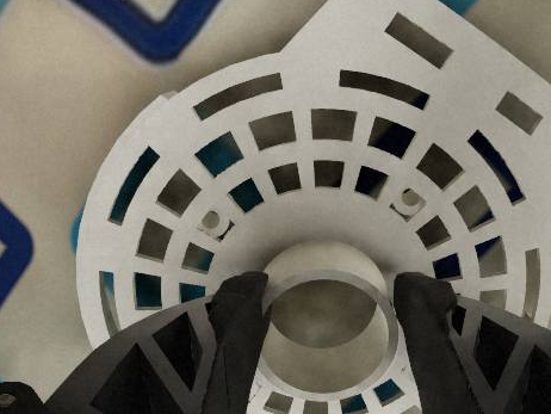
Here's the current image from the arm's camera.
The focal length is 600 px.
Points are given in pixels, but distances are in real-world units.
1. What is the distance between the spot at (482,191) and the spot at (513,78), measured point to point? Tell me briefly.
Roughly 1.0 inches in a straight line.
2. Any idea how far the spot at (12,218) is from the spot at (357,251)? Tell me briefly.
Somewhere around 3.8 inches.
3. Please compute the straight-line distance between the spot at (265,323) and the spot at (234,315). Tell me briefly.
It comes to 0.9 inches.
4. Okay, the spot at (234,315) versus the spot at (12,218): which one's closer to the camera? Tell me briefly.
The spot at (234,315), it seems.
